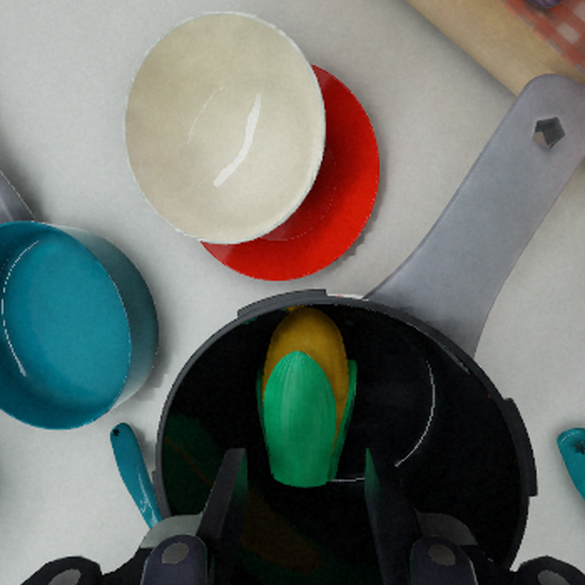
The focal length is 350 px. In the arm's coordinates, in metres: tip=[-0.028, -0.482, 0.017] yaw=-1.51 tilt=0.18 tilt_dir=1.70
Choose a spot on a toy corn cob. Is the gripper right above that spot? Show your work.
Toy corn cob: pixel (311, 445)
Spot straight below the gripper: (317, 432)
Gap right in the image ≈ -0.002 m
Gap up in the image ≈ -0.006 m
Image right, in the arm's axes = (cos(yaw), sin(yaw)) = (cos(-1.51), sin(-1.51)) = (0.061, -0.998)
Image up, in the arm's axes = (-sin(yaw), cos(yaw)) = (0.998, 0.061)
Move = gap right × image right + gap up × image up = -0.002 × (0.061, -0.998) + (-0.006) × (0.998, 0.061) = (-0.006, 0.002) m
New position = tip + move = (-0.028, -0.482) + (-0.006, 0.002) = (-0.034, -0.480) m
Distance to move = √((-0.006)² + 0.002²) = 0.006 m
Lined up (within 0.02 m)? 0.006 < 0.02, so yes
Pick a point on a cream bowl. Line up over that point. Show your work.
Cream bowl: pixel (223, 92)
Spot straight below the gripper: (317, 432)
Gap right in the image ≈ -0.049 m
Gap up in the image ≈ 0.142 m
Image right, in the arm's axes = (cos(yaw), sin(yaw)) = (cos(-1.51), sin(-1.51)) = (0.061, -0.998)
Image up, in the arm's axes = (-sin(yaw), cos(yaw)) = (0.998, 0.061)
Move = gap right × image right + gap up × image up = -0.049 × (0.061, -0.998) + 0.142 × (0.998, 0.061) = (0.139, 0.058) m
New position = tip + move = (-0.028, -0.482) + (0.139, 0.058) = (0.111, -0.424) m
Distance to move = √(0.139² + 0.058²) = 0.151 m
Lined up to begin with (within 0.02 m)? 0.151 ≥ 0.02, so no
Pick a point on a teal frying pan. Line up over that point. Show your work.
Teal frying pan: pixel (57, 336)
Spot straight below the gripper: (317, 432)
Gap right in the image ≈ -0.165 m
Gap up in the image ≈ 0.021 m
Image right, in the arm's axes = (cos(yaw), sin(yaw)) = (cos(-1.51), sin(-1.51)) = (0.061, -0.998)
Image up, in the arm's axes = (-sin(yaw), cos(yaw)) = (0.998, 0.061)
Move = gap right × image right + gap up × image up = -0.165 × (0.061, -0.998) + 0.021 × (0.998, 0.061) = (0.011, 0.166) m
New position = tip + move = (-0.028, -0.482) + (0.011, 0.166) = (-0.017, -0.316) m
Distance to move = √(0.011² + 0.166²) = 0.166 m
Lined up to begin with (within 0.02 m)? 0.166 ≥ 0.02, so no
